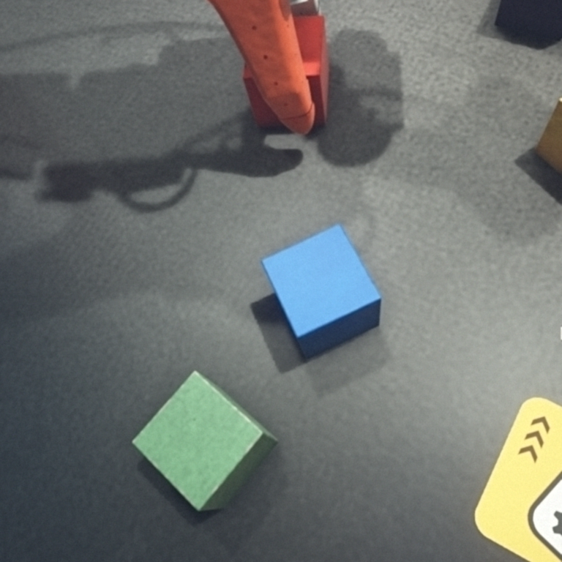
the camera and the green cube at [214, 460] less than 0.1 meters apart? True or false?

False.

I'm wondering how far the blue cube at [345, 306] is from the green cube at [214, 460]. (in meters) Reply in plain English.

Straight line: 0.060 meters.

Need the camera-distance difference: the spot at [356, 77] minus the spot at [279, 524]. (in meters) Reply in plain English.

Roughly 0.061 meters.

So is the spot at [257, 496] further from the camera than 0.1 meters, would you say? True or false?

True.

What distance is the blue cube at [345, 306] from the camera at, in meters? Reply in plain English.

Looks like 0.165 meters.

